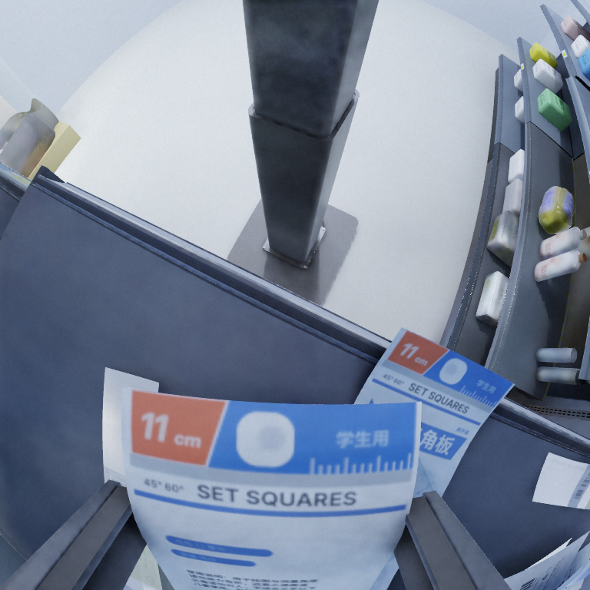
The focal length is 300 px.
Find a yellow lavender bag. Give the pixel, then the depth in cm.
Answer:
(554,207), 73.5 cm

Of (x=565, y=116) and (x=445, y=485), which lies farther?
(x=565, y=116)

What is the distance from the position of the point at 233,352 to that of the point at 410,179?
143.8cm

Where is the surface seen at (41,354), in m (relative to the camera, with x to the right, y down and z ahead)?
(-0.158, 0.037, 0.136)

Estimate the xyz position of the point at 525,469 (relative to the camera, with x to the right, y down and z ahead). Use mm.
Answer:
(153, 116, 131)

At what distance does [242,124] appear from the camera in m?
1.334

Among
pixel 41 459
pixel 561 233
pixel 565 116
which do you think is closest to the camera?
pixel 41 459

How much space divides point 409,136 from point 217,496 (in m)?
1.698

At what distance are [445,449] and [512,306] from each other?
914 mm

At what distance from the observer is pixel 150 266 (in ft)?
0.479

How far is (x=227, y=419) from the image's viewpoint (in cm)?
6.5

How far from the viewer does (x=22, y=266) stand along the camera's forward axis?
14.4cm

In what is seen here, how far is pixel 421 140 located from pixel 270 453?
1.698 m

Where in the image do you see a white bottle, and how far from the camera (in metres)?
(570,260), 0.635 metres

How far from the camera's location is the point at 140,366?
0.138 metres

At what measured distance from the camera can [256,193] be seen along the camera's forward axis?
4.161ft

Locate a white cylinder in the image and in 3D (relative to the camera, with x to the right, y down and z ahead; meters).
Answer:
[564,373], at (0.830, 0.243, 0.628)

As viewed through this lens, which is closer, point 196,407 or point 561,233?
point 196,407

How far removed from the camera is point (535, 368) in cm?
76.4

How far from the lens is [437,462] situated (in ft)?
0.427
